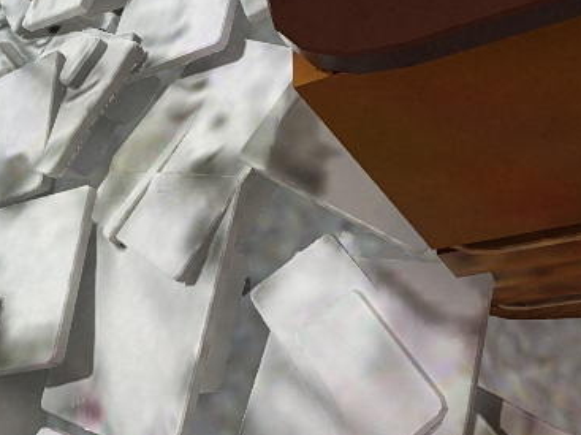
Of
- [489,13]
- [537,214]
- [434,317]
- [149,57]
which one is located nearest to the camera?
[489,13]

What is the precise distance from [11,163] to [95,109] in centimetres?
2.8

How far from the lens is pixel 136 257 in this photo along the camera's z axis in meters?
0.12

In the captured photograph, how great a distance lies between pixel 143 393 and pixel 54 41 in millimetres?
122

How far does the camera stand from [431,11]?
3.3 centimetres

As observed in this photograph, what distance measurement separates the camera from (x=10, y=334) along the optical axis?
0.397ft

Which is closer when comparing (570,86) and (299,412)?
(570,86)

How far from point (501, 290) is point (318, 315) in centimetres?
3.7

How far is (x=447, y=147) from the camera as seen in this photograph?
0.05 meters

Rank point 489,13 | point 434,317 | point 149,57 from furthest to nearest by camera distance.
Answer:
point 149,57 > point 434,317 > point 489,13

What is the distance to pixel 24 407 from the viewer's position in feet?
0.41

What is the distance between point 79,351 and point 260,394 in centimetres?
4.5

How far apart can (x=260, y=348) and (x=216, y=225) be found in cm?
3.3

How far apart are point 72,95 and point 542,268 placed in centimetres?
12.6

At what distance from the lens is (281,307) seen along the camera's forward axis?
103 millimetres

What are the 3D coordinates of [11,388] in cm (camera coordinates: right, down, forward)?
(-6.2, 3.9, 12.5)

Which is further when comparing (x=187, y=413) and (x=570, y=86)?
(x=187, y=413)

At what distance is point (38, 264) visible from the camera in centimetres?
12.7

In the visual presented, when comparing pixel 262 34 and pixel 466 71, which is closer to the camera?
pixel 466 71

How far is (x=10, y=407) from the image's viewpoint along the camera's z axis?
0.12 m

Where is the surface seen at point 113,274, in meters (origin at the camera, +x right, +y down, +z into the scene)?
(-0.039, 0.013, 0.122)

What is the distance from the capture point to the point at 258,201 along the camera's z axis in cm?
11.9

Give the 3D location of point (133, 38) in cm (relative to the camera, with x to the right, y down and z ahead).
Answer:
(-4.0, -4.7, 14.2)
